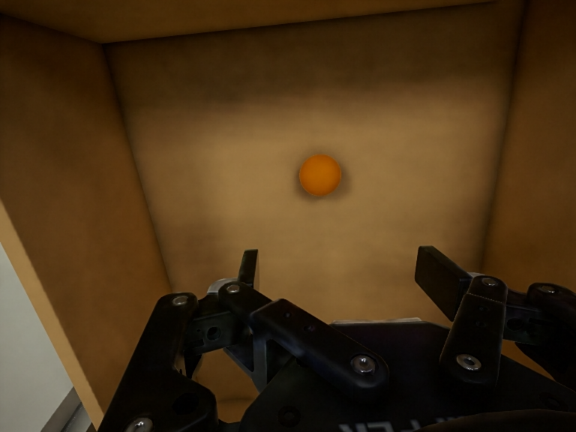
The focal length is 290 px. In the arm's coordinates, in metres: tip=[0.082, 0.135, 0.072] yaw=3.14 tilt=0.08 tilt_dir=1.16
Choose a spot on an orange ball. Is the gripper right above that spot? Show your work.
Orange ball: pixel (328, 172)
Where the gripper would land: (315, 194)
Error right in the image: about 0.010 m
Error up in the image: about 0.023 m
Image right, in the arm's axes = (cos(yaw), sin(yaw)) = (cos(3.14), sin(3.14)) = (-1.000, 0.002)
Image up, in the arm's axes = (-sin(yaw), cos(yaw)) = (-0.002, -1.000)
Move = error right * image right + error up * image up = 0.010 * (-1.000, 0.002) + 0.023 * (-0.002, -1.000) = (-0.010, -0.023) m
New position = tip + move = (0.082, 0.135) + (-0.010, -0.023) = (0.072, 0.112) m
Distance to move = sqrt((-0.010)^2 + (-0.023)^2) = 0.025 m
Lined up (within 0.02 m)? 0.025 >= 0.02, so no
